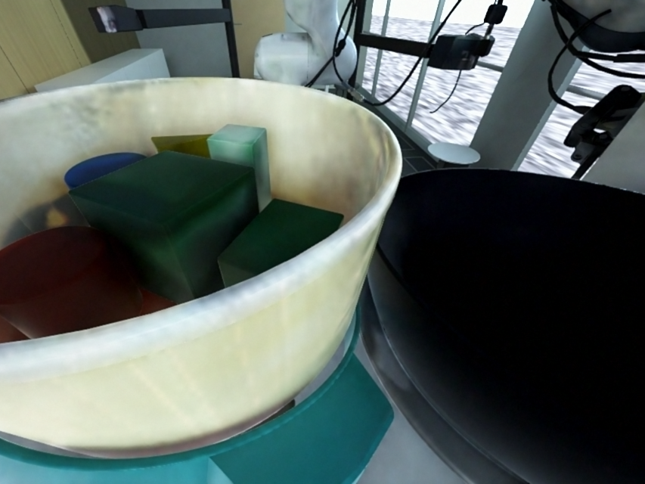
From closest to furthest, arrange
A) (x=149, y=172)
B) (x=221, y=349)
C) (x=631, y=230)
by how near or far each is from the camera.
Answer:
(x=221, y=349)
(x=149, y=172)
(x=631, y=230)

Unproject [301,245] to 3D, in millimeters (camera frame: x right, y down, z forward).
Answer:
(-7, 1, 78)

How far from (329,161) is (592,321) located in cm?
16.2

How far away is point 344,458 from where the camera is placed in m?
0.055

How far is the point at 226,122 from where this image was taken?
0.120 m

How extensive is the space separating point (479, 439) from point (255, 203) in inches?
3.93

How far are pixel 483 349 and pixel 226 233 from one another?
0.443ft

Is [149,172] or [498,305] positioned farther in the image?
[498,305]

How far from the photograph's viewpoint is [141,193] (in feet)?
0.234

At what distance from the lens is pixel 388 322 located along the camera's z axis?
0.094m

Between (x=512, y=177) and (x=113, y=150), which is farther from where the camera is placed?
(x=512, y=177)

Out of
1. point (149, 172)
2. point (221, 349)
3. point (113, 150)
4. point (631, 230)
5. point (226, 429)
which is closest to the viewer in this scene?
point (221, 349)

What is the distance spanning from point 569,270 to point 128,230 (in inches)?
8.54

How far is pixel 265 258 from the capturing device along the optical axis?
0.073 m

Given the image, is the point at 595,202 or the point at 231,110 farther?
the point at 595,202

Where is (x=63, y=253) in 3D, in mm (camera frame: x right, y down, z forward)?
(-73, 3, 68)

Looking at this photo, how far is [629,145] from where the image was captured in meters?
0.195

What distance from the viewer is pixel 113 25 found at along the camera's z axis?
0.544 m

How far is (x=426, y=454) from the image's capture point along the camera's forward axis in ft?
0.301

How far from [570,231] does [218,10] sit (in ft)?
3.770

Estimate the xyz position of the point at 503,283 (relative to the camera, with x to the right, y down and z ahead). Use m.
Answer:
(0.110, 0.026, 0.172)

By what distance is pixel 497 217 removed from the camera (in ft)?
0.570
